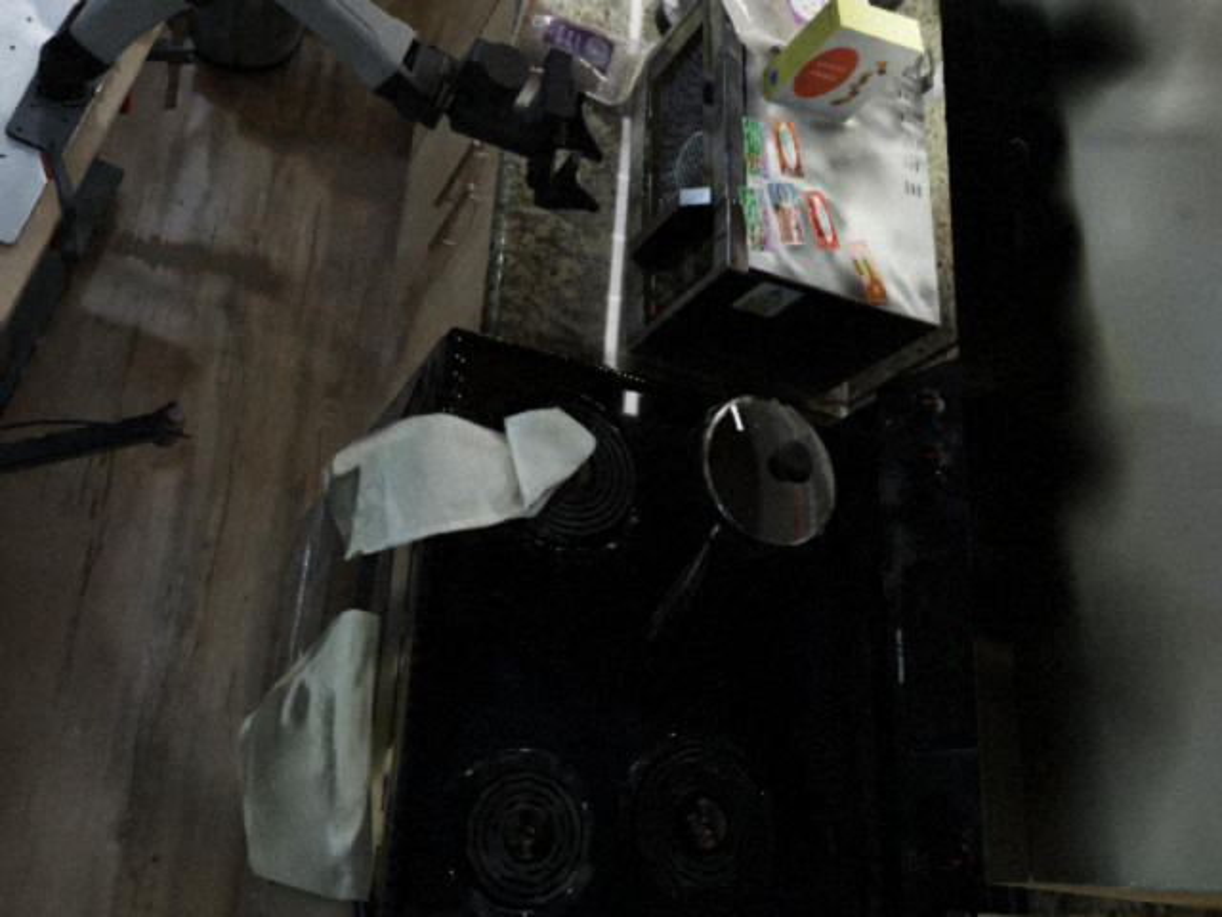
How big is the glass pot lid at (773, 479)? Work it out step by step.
Actual span ≈ 20.4 cm
Edge pixels: (734, 401), (806, 544)
Span in the image = sqrt((806 - 734)^2 + (544 - 401)^2) = 160 px
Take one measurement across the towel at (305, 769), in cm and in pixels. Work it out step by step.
Actual span ≈ 27.2 cm
Edge pixels: (303, 890), (308, 650)
Span in the image = sqrt((308 - 303)^2 + (890 - 650)^2) = 240 px
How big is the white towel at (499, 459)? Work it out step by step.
Actual span ≈ 33.5 cm
Edge pixels: (326, 500), (595, 437)
Span in the image = sqrt((595 - 326)^2 + (500 - 437)^2) = 276 px
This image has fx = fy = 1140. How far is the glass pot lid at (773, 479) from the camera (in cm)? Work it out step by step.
Distance from the camera = focal length * actual span / span in the image = 1140 * 20.4 / 160 = 145.3 cm
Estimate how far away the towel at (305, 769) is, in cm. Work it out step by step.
Distance from the camera = focal length * actual span / span in the image = 1140 * 27.2 / 240 = 129.2 cm
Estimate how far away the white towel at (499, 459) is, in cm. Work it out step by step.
Distance from the camera = focal length * actual span / span in the image = 1140 * 33.5 / 276 = 138.4 cm
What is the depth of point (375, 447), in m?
1.38
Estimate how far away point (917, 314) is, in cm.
149.4
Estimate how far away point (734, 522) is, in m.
1.41
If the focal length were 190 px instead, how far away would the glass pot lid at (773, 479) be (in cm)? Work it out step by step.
Distance from the camera = focal length * actual span / span in the image = 190 * 20.4 / 160 = 24.2 cm
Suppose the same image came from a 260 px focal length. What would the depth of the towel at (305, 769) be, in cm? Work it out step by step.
Distance from the camera = focal length * actual span / span in the image = 260 * 27.2 / 240 = 29.5 cm
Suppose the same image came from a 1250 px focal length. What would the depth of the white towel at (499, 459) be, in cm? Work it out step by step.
Distance from the camera = focal length * actual span / span in the image = 1250 * 33.5 / 276 = 151.7 cm
